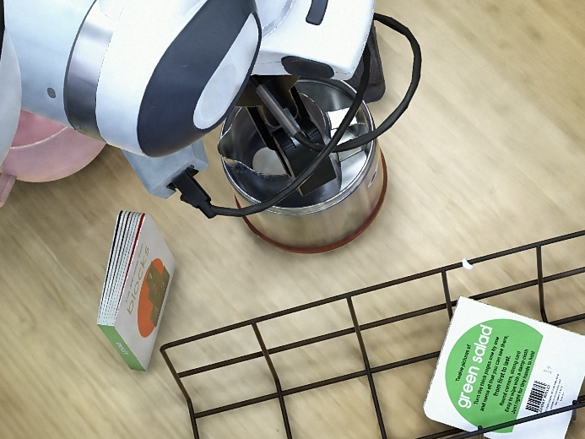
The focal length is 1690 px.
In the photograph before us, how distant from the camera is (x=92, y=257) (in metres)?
1.309

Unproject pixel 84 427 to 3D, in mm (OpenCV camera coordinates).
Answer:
(-153, 154, 1256)

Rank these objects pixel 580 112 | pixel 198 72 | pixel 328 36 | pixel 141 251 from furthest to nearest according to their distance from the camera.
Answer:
pixel 580 112 → pixel 141 251 → pixel 328 36 → pixel 198 72

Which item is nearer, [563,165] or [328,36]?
[328,36]

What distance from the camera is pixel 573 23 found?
1329mm

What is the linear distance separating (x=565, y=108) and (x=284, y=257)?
9.66 inches

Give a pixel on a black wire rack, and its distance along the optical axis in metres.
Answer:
(528, 284), 1.196 metres

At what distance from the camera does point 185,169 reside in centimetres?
102.6

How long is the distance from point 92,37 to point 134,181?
0.435 metres

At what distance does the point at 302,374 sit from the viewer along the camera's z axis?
1248 mm

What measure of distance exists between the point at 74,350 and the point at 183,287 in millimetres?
95

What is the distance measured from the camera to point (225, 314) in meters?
1.275

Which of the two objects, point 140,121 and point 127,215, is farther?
point 127,215

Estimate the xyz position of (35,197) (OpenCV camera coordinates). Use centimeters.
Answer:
(-20.2, -1.7, 133.6)

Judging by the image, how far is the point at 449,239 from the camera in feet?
4.175

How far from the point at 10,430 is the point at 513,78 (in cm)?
46.9

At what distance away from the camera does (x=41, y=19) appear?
0.910 meters

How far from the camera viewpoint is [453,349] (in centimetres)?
118.7
